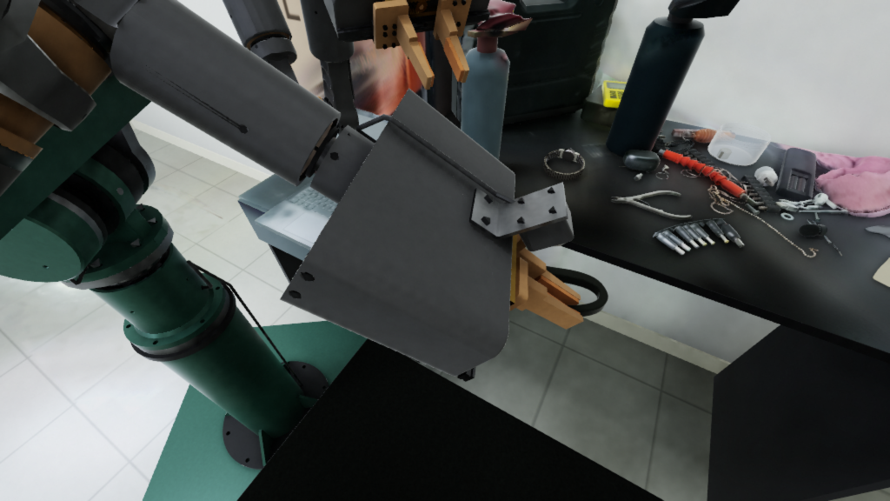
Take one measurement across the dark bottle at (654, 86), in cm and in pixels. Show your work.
Real size ≈ 8.3 cm
Opposite edges: (629, 75), (676, 96)
Size in pixels = sqrt((676 - 629)^2 + (96 - 75)^2) = 51 px
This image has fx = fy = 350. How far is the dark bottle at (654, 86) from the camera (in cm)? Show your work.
Depth = focal length * real size / size in pixels = 350 * 8.3 / 51 = 57.0 cm
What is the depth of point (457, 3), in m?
0.292
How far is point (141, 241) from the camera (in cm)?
42.2
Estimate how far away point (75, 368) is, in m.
1.200
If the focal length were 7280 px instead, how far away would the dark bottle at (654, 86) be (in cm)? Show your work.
Depth = focal length * real size / size in pixels = 7280 * 8.3 / 51 = 1184.8 cm
